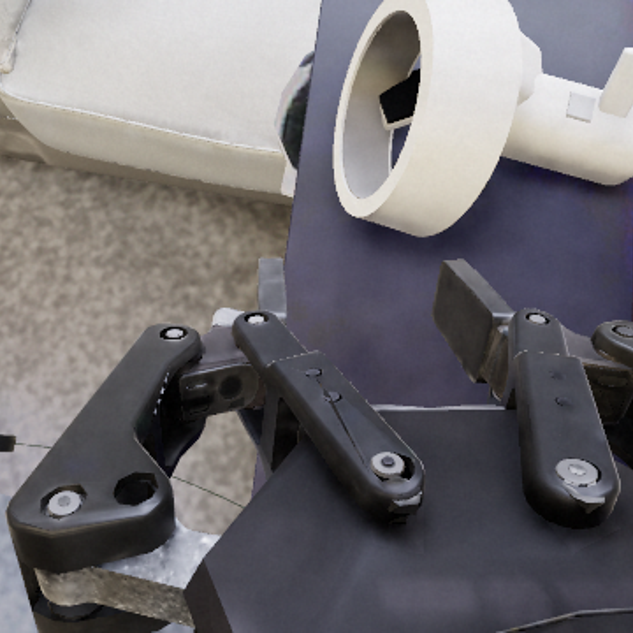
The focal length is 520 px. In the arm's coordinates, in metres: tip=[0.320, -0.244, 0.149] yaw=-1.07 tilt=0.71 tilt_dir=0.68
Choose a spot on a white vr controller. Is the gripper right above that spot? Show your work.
White vr controller: pixel (487, 88)
Spot straight below the gripper: (346, 320)
Gap right in the picture ≈ 0.043 m
Gap up in the picture ≈ 0.058 m
Picture right, in the arm's axes = (cos(yaw), sin(yaw)) = (cos(-1.07), sin(-1.07)) = (0.480, -0.877)
Picture up, in the arm's axes = (-sin(yaw), cos(yaw)) = (0.877, 0.480)
Move = gap right × picture right + gap up × picture up = 0.043 × (0.480, -0.877) + 0.058 × (0.877, 0.480) = (0.072, -0.010) m
New position = tip + move = (0.320, -0.244) + (0.072, -0.010) = (0.392, -0.254) m
Length of the move = √(0.072² + (-0.010)²) = 0.073 m
Lined up (within 0.02 m)? 0.073 ≥ 0.02, so no
